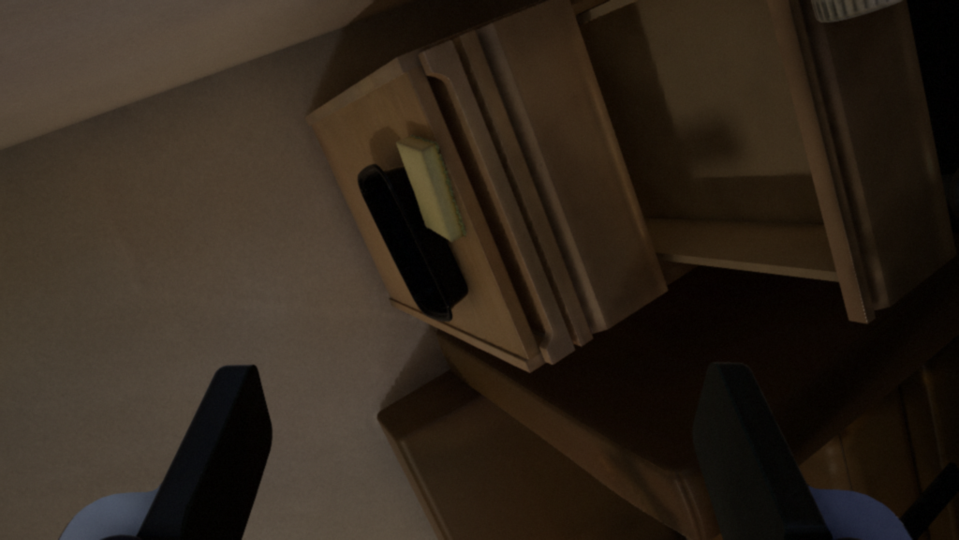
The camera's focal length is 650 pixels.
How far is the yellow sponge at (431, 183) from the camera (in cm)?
72.5
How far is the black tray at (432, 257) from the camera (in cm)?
80.0
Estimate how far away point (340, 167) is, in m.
1.123
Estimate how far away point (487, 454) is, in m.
1.219
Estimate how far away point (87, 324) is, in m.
1.054
